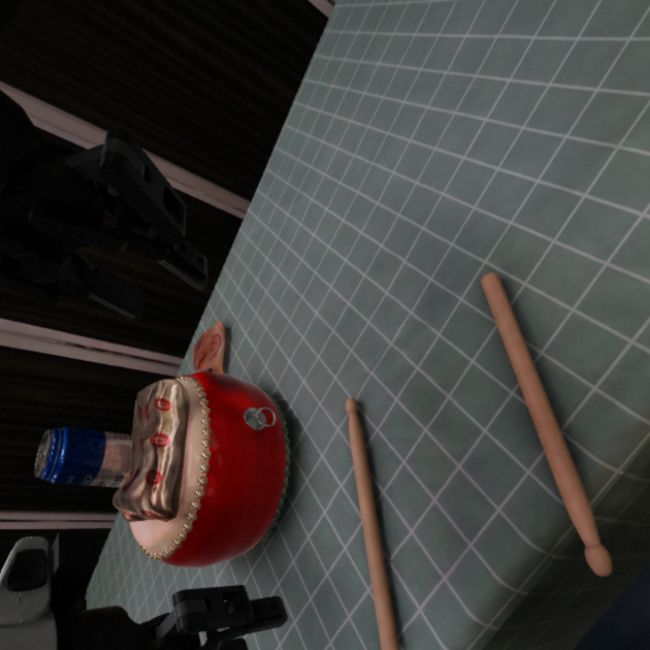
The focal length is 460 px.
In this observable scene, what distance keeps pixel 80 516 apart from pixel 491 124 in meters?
1.40

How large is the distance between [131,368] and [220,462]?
2.802 feet

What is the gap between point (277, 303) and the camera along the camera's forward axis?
693mm

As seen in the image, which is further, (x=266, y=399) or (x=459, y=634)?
(x=266, y=399)

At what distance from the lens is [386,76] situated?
613 mm

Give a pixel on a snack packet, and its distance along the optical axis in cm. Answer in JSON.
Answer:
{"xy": [158, 475], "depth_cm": 47.7}

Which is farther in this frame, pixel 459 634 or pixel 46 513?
pixel 46 513

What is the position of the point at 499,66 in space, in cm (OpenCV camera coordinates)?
(17.1, -25.1, 46.4)

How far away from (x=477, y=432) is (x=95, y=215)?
317mm

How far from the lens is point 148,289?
1163mm

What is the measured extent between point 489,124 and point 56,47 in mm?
792

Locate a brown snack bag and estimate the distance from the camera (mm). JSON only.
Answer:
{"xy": [214, 353], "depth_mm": 776}

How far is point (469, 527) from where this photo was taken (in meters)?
0.36

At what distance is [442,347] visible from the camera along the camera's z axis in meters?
0.43

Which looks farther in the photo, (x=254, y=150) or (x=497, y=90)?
(x=254, y=150)

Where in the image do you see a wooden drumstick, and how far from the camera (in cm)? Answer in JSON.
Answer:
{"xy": [384, 632], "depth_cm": 38.0}

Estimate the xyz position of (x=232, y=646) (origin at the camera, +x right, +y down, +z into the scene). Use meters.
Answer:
(-0.081, 0.284, 0.396)

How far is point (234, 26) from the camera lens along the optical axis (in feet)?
2.76

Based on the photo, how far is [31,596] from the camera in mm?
293

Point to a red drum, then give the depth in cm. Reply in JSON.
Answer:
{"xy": [231, 443], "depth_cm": 50.1}

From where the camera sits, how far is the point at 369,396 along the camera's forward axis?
48.8 centimetres
